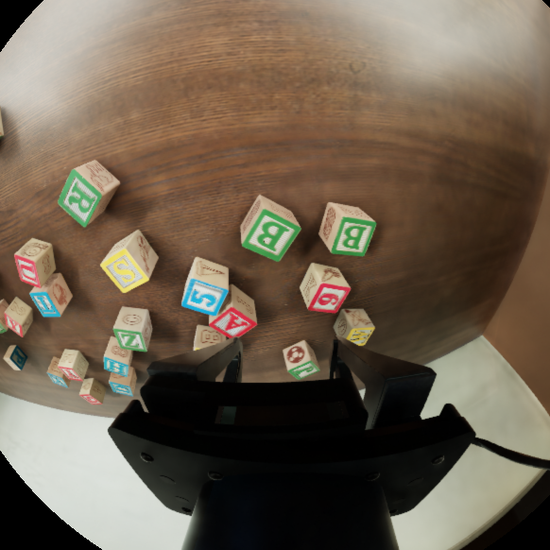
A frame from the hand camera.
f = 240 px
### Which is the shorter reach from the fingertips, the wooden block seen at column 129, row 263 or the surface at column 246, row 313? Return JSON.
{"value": "surface at column 246, row 313"}

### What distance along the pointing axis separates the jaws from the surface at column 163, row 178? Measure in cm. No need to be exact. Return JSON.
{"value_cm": 3}

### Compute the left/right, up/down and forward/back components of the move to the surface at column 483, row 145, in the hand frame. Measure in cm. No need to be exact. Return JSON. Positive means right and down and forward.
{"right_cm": 21, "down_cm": -16, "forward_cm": 8}

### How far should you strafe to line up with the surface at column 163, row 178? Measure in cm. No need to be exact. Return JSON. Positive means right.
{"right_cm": -9}

